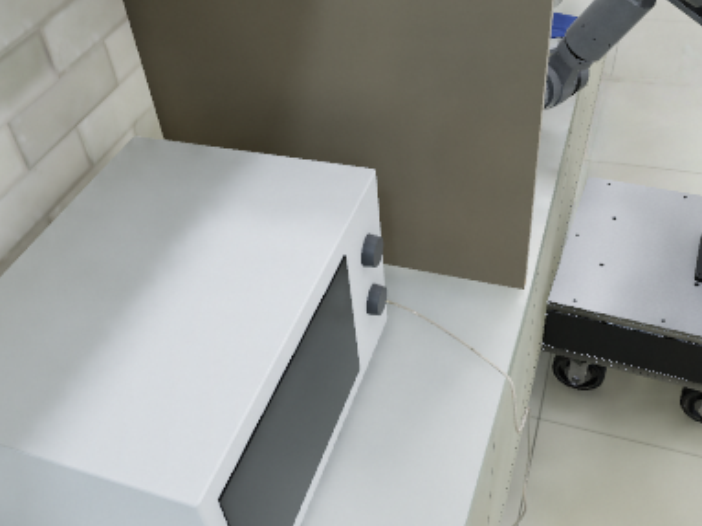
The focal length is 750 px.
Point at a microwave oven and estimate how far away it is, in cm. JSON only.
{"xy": [222, 328], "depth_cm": 76.9}
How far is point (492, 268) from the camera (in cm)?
114.8
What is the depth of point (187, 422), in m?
0.69
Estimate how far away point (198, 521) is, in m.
0.64
